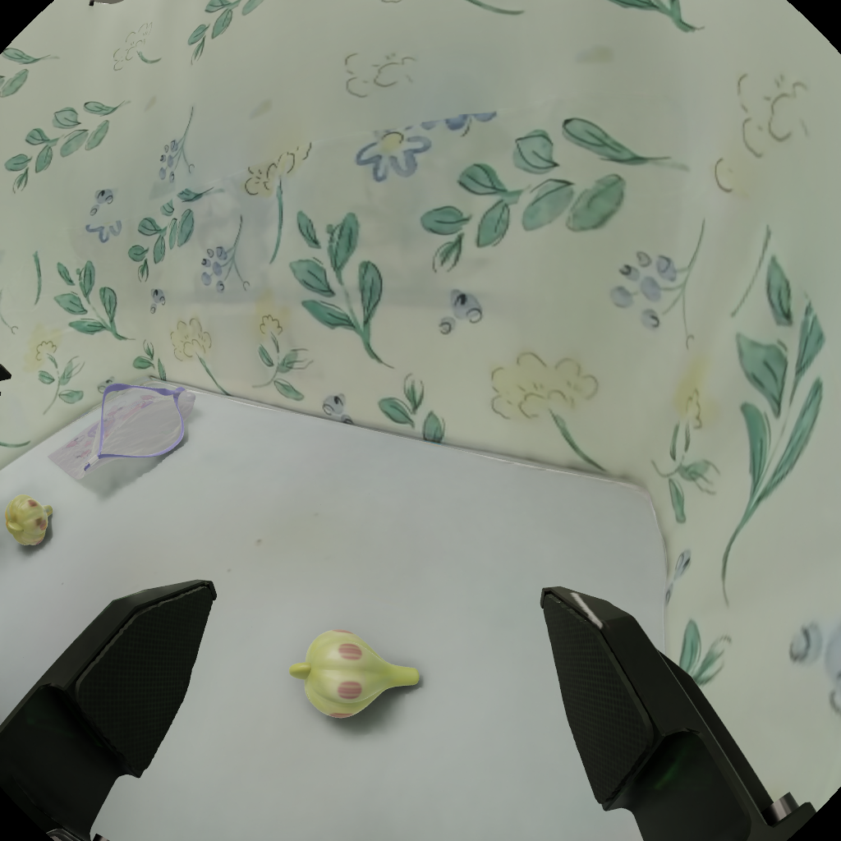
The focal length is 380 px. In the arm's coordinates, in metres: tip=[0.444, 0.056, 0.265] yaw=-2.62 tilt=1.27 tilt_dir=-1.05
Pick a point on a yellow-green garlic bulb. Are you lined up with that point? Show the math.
Yellow-green garlic bulb: at (327, 668)
Where the gripper would land, going straight down: (402, 754)
Error right in the image ≈ -0.043 m
Error up in the image ≈ 0.042 m
Image right, in the arm's axes = (cos(yaw), sin(yaw)) = (cos(-2.62), sin(-2.62)) = (-0.867, -0.498)
Image up, in the arm's axes = (-sin(yaw), cos(yaw)) = (0.498, -0.867)
Move = error right × image right + error up × image up = -0.043 × (-0.867, -0.498) + 0.042 × (0.498, -0.867) = (0.058, -0.015) m
New position = tip + move = (0.444, 0.056) + (0.058, -0.015) = (0.502, 0.041) m
Length of the move = √(0.058² + (-0.015)²) = 0.060 m
Lined up (within 0.02 m)? 0.060 ≥ 0.02, so no
